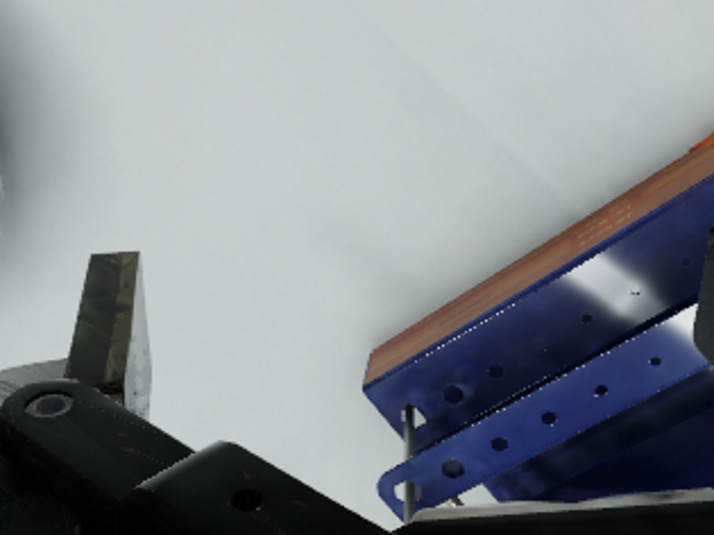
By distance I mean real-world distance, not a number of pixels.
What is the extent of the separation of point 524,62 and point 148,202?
0.171 m

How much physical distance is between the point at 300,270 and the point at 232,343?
5.2 cm

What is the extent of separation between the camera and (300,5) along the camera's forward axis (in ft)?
1.310

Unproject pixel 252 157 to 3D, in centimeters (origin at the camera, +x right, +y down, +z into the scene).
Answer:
(-4.4, -4.7, 43.0)

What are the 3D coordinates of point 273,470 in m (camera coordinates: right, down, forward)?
(-0.007, 0.018, 0.087)

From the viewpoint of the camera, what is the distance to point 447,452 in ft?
1.268

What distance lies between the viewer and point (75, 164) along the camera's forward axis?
44.2cm

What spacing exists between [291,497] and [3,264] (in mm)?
419

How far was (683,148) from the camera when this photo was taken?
15.98 inches

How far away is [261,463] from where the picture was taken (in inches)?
3.47

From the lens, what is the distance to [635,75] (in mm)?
396

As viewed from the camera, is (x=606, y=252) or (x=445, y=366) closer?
(x=606, y=252)

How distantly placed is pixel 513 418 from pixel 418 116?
0.413 feet

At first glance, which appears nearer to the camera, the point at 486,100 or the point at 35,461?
the point at 35,461

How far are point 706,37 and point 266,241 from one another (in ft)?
0.632

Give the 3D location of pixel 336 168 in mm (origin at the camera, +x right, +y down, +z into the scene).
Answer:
(-9, -41, 427)

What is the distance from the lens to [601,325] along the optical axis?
16.03 inches

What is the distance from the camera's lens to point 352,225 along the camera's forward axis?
1.437ft

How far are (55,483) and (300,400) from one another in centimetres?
39.0

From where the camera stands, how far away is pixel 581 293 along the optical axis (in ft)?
1.321

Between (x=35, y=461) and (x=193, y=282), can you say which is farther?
(x=193, y=282)

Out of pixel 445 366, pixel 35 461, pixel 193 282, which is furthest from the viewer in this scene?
pixel 193 282

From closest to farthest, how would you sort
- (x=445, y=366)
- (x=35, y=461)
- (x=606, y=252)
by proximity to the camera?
(x=35, y=461), (x=606, y=252), (x=445, y=366)
